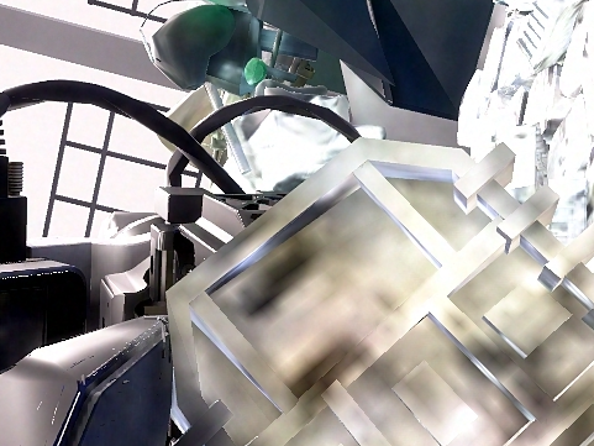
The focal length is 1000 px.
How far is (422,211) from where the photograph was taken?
0.335 ft

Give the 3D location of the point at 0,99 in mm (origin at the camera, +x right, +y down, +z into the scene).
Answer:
(-77, -32, 269)

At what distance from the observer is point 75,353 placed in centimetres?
8.5

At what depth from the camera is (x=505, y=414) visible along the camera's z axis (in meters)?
0.096

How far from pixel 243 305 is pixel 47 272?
0.585ft

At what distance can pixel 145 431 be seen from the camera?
0.090 metres

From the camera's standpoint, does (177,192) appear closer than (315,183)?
No

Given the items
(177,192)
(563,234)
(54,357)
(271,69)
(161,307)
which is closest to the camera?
(54,357)

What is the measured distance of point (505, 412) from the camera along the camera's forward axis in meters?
0.096

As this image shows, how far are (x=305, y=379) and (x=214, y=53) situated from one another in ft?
2.157

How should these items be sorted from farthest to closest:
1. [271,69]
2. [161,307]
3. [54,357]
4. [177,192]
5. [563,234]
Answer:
[271,69] > [563,234] > [177,192] > [161,307] > [54,357]

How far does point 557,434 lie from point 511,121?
1.536ft

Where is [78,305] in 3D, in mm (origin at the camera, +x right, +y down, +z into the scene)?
(-59, 22, 276)

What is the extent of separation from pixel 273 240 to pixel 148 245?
0.197 meters

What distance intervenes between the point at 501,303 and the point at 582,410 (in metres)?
0.013

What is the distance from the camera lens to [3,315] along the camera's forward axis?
273mm

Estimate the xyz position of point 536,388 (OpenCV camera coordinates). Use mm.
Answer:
(22, 15, 91)

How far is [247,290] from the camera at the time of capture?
0.330ft

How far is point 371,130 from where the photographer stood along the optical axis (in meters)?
0.723

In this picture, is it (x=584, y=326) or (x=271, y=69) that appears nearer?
(x=584, y=326)

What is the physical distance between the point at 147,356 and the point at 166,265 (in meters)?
0.180

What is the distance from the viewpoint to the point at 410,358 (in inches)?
3.85
